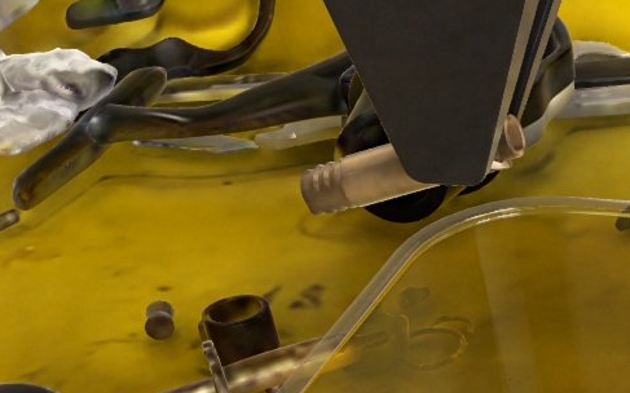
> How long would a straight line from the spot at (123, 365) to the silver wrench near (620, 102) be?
around 13.2 cm
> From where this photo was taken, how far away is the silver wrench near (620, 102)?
around 49.9 cm
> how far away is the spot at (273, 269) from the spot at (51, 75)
around 8.2 cm
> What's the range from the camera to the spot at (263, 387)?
around 40.7 cm
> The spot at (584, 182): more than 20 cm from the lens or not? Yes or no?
yes
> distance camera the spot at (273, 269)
around 46.7 cm
